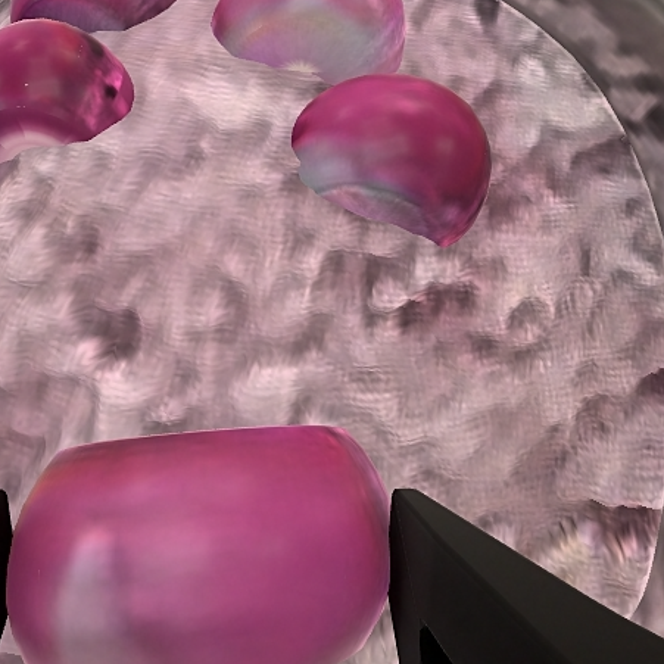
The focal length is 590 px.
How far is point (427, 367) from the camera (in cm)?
12.2
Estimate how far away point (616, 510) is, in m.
0.130
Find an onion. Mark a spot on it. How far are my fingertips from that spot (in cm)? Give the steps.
Where the fingertips would meet: at (201, 532), depth: about 7.4 cm
Onion: at (186, 610), depth: about 5.8 cm
Forward = object depth - fingertip depth = 5.8 - 7.4 = -1.6 cm
Right of the fingertips: about 0.0 cm
Down from the fingertips: about 0.1 cm
Total distance = sqrt(forward^2 + right^2 + down^2) = sqrt((-1.6)^2 + 0.0^2 + 0.1^2) = 1.6 cm
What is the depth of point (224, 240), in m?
0.119
